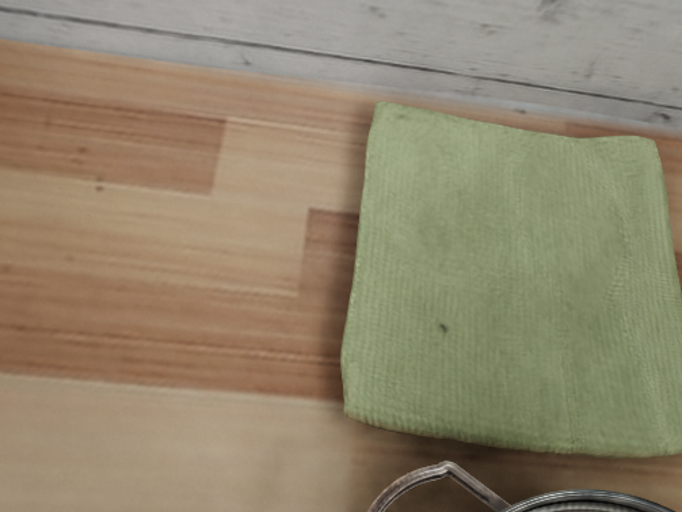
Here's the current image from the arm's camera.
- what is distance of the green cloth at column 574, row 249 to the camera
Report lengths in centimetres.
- 19.1 cm
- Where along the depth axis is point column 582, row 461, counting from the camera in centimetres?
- 17.2 cm
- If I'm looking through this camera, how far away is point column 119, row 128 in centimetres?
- 20.7 cm
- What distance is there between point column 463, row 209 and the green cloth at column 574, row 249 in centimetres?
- 3.8 cm
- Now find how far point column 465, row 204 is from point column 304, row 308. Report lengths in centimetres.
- 6.1 cm
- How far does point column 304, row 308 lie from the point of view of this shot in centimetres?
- 18.6 cm
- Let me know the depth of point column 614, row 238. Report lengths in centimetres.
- 19.2 cm
